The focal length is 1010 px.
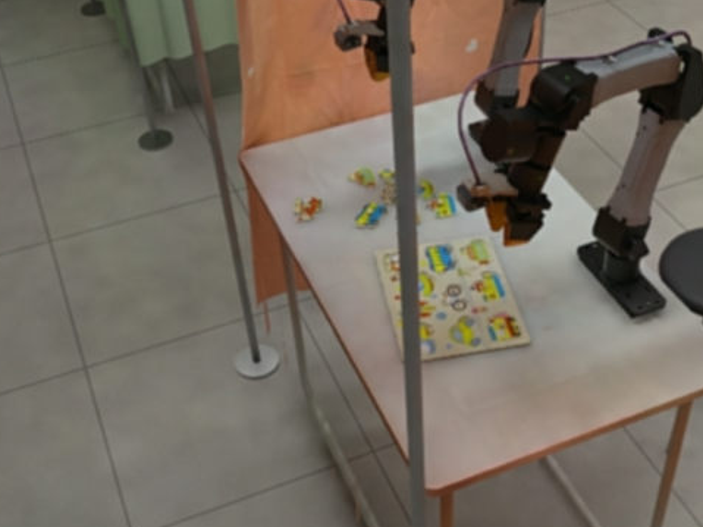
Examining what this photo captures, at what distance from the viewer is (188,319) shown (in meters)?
2.890

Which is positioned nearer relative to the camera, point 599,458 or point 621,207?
point 621,207

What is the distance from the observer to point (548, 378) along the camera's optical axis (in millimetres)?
1631

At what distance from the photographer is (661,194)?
10.442ft

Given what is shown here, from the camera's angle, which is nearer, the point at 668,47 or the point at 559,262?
the point at 668,47

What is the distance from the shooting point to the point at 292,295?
2401 millimetres

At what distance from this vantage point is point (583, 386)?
5.286 feet

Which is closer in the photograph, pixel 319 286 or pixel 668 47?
pixel 668 47

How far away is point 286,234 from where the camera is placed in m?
1.965

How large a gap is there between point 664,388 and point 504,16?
0.780m

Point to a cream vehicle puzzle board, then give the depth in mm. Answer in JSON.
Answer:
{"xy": [442, 267], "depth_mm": 1853}

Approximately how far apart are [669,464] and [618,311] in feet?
1.039

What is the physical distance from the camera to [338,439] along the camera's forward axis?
2.514m

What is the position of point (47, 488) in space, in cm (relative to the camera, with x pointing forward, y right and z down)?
(246.7, -73.4, 54.5)

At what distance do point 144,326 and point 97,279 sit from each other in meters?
0.274

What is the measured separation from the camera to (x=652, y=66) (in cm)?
147.6

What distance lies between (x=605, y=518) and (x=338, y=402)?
74.0 centimetres

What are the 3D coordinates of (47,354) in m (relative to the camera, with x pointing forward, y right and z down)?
(2.821, -0.834, 0.252)
